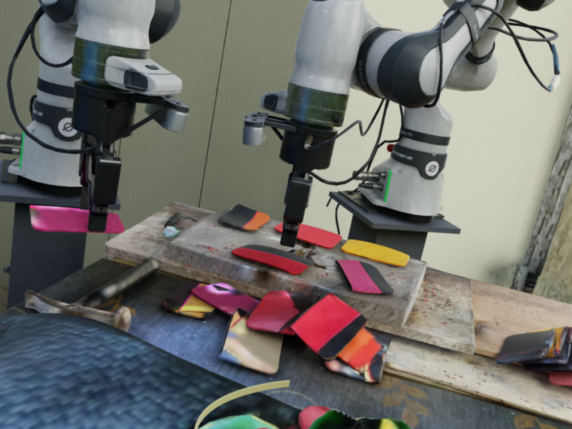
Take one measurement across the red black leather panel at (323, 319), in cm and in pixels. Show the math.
True size ≈ 7.0 cm
Opposite edges: (310, 306), (348, 343)
Size in the image = √((348 - 310)² + (343 - 306)²) = 53 px
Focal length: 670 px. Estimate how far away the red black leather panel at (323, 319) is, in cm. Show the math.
Distance from the camera = focal length · true size / size in the image = 670 · 7.0 / 53 = 88.5 cm
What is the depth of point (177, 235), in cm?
115.2
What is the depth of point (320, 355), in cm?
82.1
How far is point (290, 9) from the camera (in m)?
2.029
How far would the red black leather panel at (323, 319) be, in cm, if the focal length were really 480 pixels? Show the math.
Distance from the camera = focal length · true size / size in the image = 480 · 7.0 / 53 = 63.4 cm
